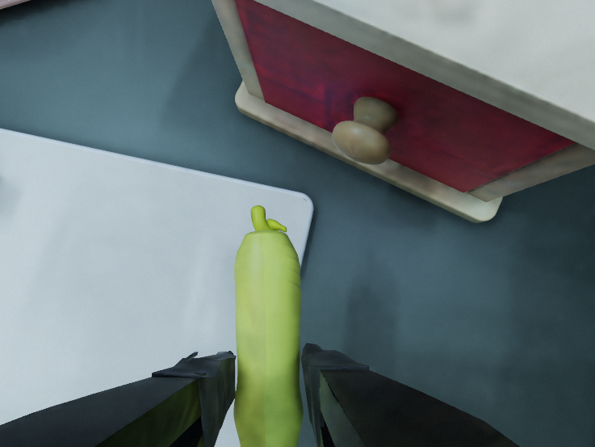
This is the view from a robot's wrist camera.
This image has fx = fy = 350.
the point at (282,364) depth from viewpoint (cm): 10.3
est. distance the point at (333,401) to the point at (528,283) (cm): 16.1
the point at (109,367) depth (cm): 17.9
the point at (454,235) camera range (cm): 18.6
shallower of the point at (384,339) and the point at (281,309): point at (281,309)
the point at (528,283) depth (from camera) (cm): 18.2
